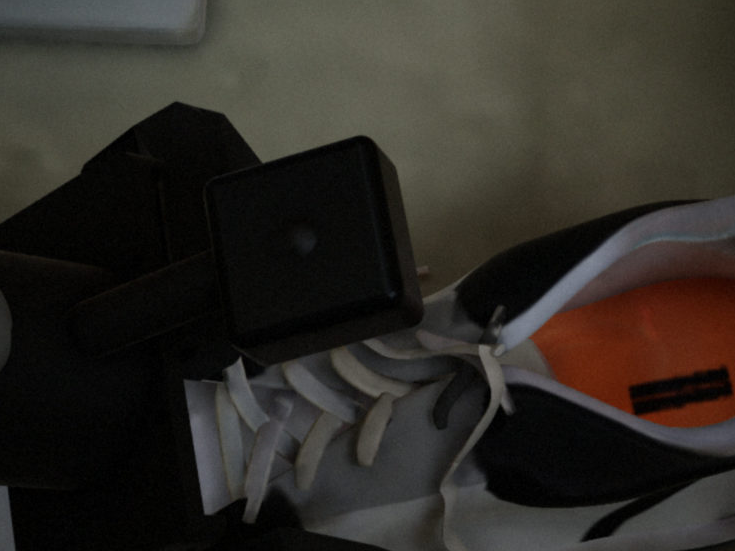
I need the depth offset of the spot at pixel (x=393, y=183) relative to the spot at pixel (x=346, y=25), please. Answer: -11.0 inches
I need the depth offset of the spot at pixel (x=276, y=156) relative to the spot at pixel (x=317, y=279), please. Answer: 11.0 inches
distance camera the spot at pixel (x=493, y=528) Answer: 25.9 inches
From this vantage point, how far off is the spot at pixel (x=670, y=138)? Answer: 29.5 inches
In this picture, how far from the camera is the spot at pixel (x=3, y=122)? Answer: 29.6 inches
